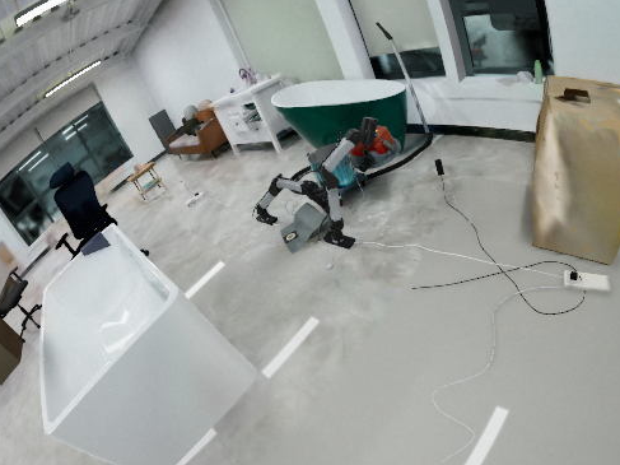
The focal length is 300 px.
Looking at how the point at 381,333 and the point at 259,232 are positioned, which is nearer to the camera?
the point at 381,333

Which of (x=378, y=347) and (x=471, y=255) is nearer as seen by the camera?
(x=378, y=347)

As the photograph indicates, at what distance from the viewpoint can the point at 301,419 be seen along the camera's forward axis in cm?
96.8

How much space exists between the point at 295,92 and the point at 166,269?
6.741ft

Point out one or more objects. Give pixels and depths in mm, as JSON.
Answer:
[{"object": "grey bent sheet", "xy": [306, 214], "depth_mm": 1871}, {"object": "white power strip", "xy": [587, 282], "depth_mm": 844}, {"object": "cardboard box", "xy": [591, 195], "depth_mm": 772}, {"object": "office chair", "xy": [98, 215], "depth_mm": 1961}, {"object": "white cabinet drawer", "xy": [242, 119], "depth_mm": 2940}, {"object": "dark cloth", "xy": [101, 241], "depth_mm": 1760}]

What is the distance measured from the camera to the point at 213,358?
996 mm

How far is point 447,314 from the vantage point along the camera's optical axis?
3.592 ft

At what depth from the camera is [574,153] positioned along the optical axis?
750 mm

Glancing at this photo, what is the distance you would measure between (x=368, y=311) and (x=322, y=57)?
8.482 ft

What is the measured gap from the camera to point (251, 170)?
3.171 metres

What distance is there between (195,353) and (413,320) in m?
0.855

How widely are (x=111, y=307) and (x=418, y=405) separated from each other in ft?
6.781

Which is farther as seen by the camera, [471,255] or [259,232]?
[259,232]

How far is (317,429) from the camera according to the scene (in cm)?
91.6

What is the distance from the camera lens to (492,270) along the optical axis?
1.153m

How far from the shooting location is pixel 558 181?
86.0cm

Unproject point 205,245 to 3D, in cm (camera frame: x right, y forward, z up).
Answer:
(-82.3, 224.7, -10.1)

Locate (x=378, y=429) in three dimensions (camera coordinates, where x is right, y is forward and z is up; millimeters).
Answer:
(234, 844, -675)
